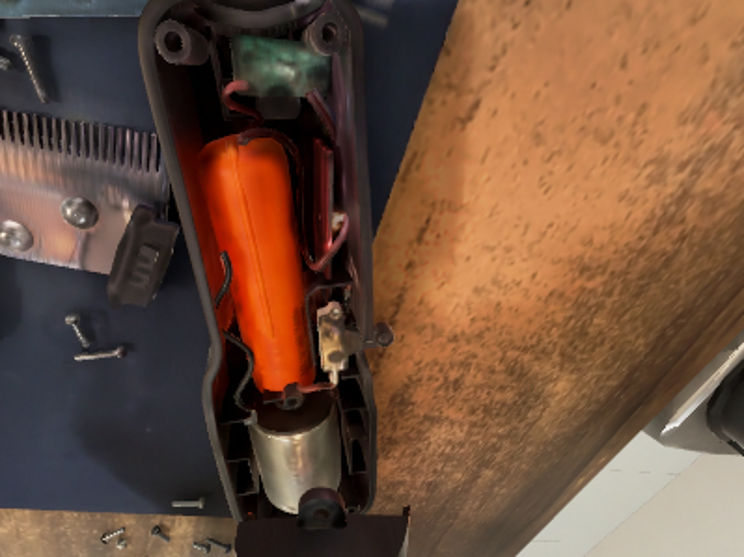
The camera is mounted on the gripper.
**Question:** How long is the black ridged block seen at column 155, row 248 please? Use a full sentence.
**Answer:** Judging from the image, the black ridged block seen at column 155, row 248 is about 25 mm long.

